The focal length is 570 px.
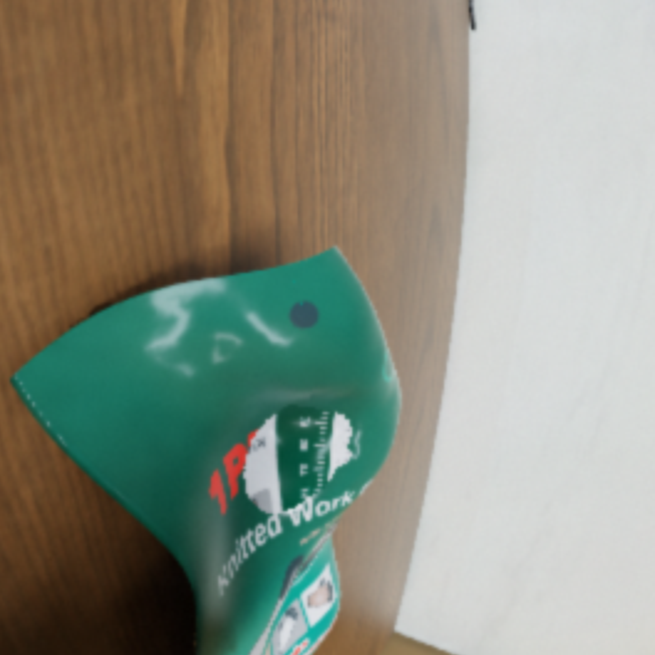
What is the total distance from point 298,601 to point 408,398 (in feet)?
0.644

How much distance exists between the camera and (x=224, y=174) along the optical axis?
16.6cm

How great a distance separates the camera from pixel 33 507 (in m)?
0.119

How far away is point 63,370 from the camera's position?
120 mm

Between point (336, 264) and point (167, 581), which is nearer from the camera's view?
point (336, 264)

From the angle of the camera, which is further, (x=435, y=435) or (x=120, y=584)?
(x=435, y=435)

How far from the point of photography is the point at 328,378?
0.163 m

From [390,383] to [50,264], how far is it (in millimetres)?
115

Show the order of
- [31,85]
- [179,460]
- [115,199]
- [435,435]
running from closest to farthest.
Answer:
[31,85] < [115,199] < [179,460] < [435,435]

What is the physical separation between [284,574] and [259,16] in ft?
0.641

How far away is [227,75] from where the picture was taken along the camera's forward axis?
0.157 m

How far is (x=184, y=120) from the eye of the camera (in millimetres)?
145

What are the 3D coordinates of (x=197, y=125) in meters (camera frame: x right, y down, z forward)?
(-0.034, -0.057, 0.150)

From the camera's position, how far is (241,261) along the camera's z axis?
0.184 metres

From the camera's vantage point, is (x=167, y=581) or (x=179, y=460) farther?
(x=167, y=581)

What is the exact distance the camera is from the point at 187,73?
14.2 centimetres

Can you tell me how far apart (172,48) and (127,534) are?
140mm

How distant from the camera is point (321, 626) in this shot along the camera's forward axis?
27.1 centimetres

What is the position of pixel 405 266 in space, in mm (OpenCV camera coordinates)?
(48, -38, 348)

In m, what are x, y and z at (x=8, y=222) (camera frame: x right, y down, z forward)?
(-0.063, -0.023, 0.101)

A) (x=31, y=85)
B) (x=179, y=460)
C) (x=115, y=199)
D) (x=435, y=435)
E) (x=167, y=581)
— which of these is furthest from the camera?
(x=435, y=435)

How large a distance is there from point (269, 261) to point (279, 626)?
0.172 m

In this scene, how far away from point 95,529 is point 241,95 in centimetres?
13.6
